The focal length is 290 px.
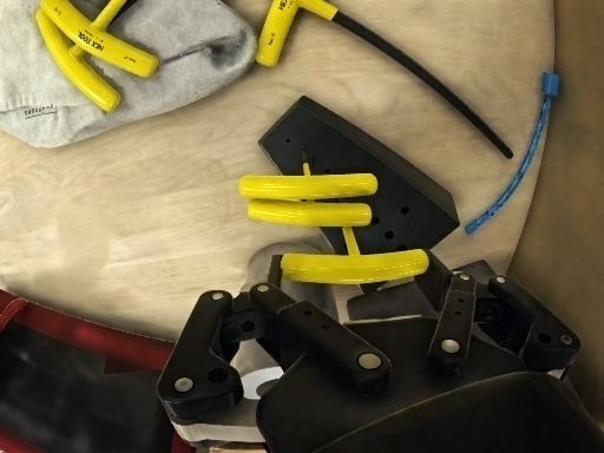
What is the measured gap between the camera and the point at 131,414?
26.5 cm

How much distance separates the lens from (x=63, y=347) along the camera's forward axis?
0.296 m

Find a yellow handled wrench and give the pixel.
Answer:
[93,43]

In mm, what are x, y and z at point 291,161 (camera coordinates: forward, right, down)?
(244, -9, -57)

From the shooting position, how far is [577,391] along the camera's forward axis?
190 mm

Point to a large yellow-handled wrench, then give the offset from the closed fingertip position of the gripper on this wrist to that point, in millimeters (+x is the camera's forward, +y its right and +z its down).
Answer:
[280,15], offset (7, -45, -181)

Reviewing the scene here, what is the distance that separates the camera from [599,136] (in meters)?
0.165

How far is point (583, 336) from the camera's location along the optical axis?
0.658 ft

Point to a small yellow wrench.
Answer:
[294, 268]

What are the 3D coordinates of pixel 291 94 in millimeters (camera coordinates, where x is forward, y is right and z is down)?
(228, -9, -113)

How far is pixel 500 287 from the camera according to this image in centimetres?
10.3

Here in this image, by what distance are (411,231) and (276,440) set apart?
0.246m

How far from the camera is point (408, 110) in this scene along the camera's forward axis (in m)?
0.239

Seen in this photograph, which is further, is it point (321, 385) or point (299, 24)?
point (299, 24)

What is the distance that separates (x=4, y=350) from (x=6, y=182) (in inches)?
10.30

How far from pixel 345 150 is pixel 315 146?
25mm

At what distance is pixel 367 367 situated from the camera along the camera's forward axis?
0.065 m

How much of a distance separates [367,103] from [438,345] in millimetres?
220

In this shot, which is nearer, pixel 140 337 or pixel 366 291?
pixel 366 291

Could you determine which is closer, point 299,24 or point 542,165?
point 299,24
